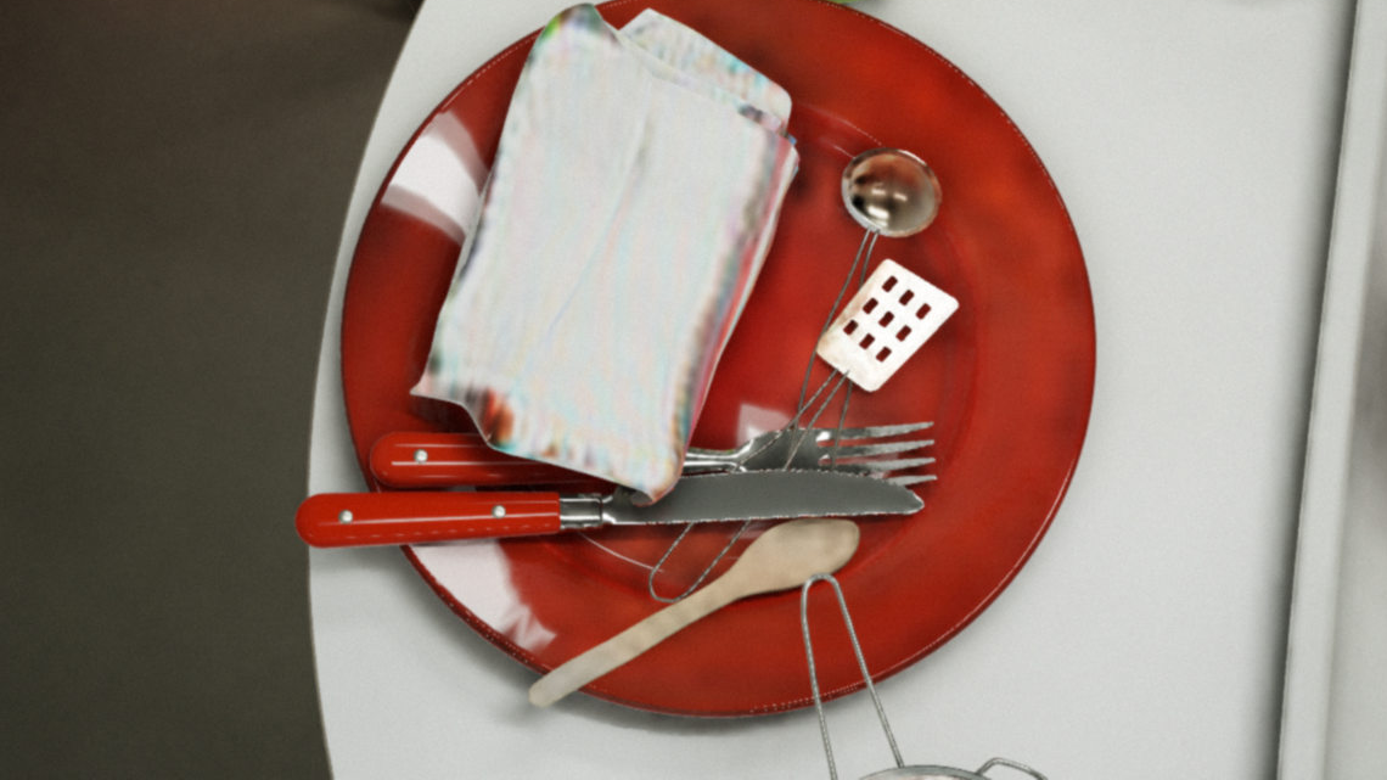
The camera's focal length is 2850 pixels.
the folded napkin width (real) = 9.7 centimetres
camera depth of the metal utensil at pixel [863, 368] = 98.5 centimetres
